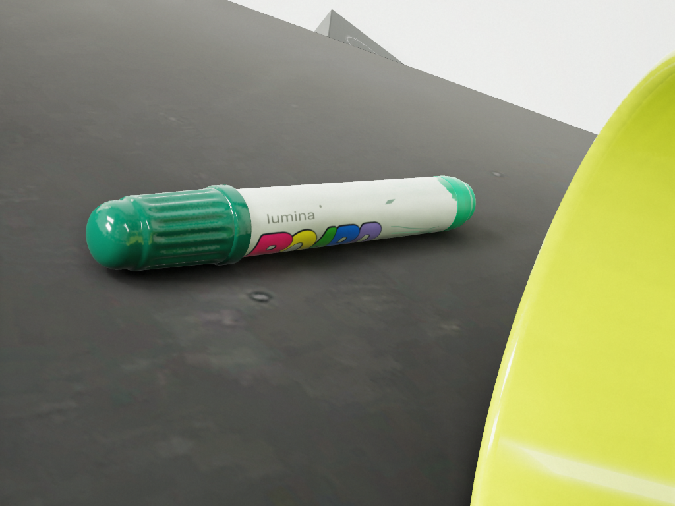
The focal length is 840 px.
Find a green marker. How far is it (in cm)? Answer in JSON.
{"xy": [293, 226], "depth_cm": 20.0}
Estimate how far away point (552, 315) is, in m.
0.142
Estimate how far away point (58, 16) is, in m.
0.354
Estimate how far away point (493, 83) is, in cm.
83.8
